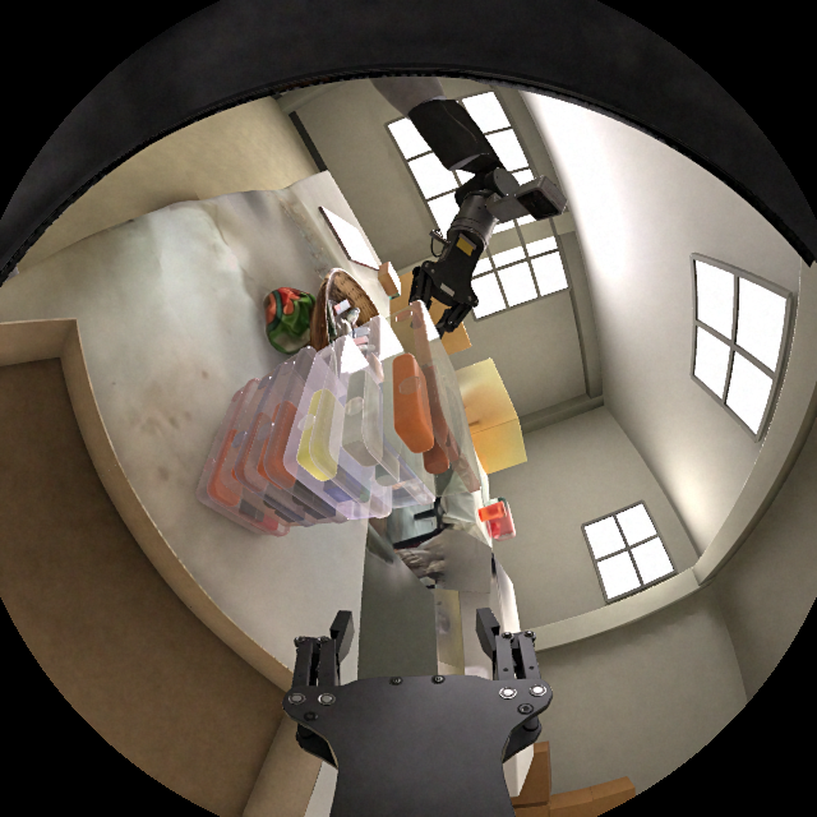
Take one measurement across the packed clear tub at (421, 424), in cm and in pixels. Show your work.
Physical size ~ 16.2 cm
Edges: (398, 311), (442, 496)
Apparent size = sqrt((442 - 398)**2 + (496 - 311)**2) = 190 px
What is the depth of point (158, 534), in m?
0.147
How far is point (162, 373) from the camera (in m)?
0.242
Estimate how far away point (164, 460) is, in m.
0.220
